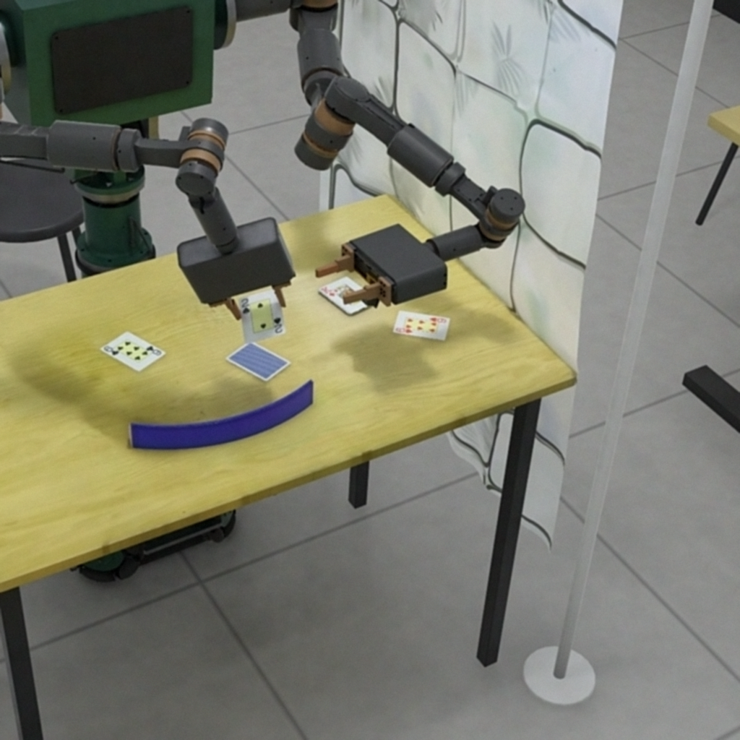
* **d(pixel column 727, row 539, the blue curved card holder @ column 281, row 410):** 1.32 m.
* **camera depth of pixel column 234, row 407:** 2.10 m.
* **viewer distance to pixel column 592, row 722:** 2.59 m.
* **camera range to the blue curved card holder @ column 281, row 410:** 2.06 m.
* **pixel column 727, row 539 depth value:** 2.98 m.
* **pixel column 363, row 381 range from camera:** 2.17 m.
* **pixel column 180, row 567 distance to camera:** 2.84 m.
